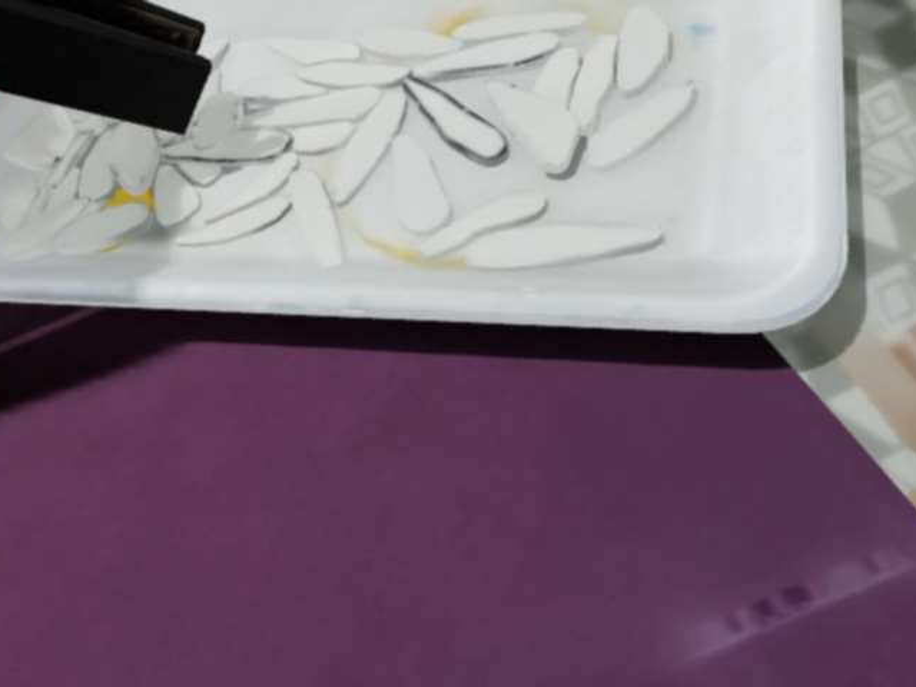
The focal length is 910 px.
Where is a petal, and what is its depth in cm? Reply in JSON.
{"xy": [235, 231], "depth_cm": 28.3}
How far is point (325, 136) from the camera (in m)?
0.298
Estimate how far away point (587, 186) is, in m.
0.261
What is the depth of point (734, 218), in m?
0.238
